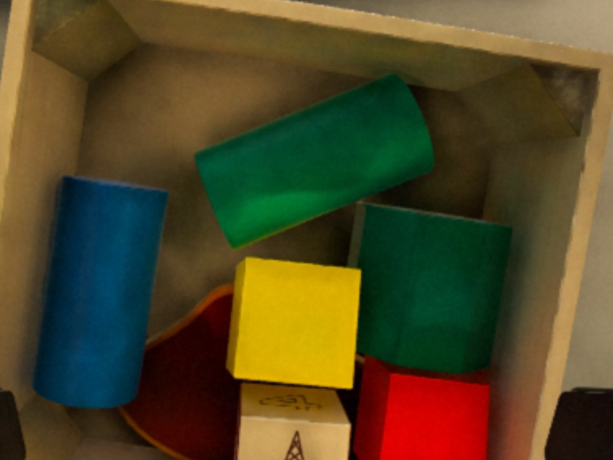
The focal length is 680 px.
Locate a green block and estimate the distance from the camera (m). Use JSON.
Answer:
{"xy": [402, 267], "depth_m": 0.171}

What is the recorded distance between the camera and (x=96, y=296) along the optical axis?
0.570 feet

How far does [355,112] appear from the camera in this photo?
6.98 inches

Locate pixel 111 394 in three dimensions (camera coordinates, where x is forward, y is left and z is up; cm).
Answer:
(17.9, 5.2, -4.3)

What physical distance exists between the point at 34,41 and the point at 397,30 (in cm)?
7.9

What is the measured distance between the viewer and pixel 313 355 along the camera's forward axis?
0.166m

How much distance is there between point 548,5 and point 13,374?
0.608 ft

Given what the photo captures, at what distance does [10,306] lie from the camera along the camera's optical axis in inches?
6.27

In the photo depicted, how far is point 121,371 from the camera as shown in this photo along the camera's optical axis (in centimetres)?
18.0

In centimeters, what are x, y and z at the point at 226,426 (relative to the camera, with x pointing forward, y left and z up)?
(19.8, 2.3, -5.7)

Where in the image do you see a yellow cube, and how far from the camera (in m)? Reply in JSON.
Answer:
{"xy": [311, 312], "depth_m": 0.167}

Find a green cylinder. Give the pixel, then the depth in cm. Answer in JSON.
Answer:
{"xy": [254, 182], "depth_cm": 17.4}

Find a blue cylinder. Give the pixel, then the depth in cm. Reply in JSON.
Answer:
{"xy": [104, 369], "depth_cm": 17.7}

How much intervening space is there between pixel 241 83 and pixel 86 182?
0.185 ft

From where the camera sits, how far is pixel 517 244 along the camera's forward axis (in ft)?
0.591

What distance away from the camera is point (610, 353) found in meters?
0.221

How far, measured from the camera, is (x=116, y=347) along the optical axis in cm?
17.8

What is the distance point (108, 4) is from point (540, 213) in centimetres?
11.3
